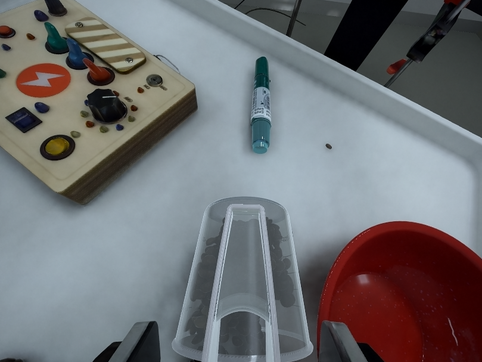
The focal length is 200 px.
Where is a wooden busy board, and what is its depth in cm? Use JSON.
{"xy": [100, 117], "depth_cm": 16.7}
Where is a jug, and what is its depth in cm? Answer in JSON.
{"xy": [226, 327], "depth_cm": 9.4}
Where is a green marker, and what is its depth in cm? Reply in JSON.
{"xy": [260, 147], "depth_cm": 20.3}
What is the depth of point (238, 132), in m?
0.227
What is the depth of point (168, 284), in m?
0.162
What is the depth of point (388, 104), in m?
0.261
